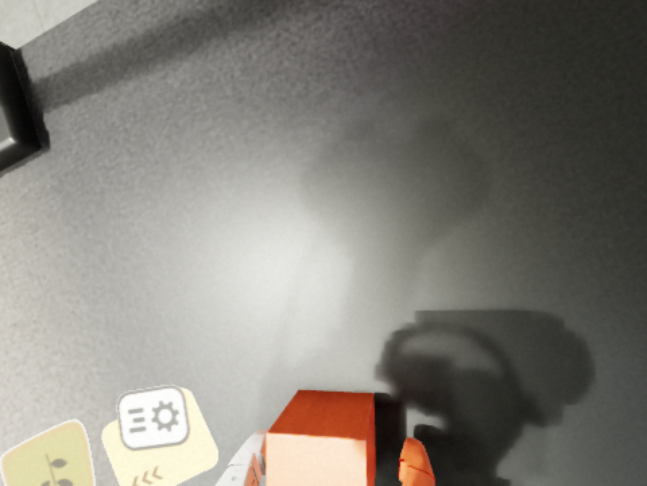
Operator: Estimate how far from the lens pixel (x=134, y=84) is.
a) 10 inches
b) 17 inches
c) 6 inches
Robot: c) 6 inches
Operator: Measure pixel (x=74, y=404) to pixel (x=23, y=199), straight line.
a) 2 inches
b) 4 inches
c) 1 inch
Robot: b) 4 inches
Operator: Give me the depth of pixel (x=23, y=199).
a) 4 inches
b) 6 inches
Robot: b) 6 inches
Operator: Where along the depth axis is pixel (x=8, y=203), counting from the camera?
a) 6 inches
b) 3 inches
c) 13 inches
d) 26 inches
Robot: a) 6 inches
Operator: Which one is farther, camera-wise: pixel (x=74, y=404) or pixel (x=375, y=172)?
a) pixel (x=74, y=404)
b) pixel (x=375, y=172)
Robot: a) pixel (x=74, y=404)
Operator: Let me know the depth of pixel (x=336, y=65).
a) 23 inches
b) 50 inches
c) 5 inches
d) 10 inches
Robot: c) 5 inches
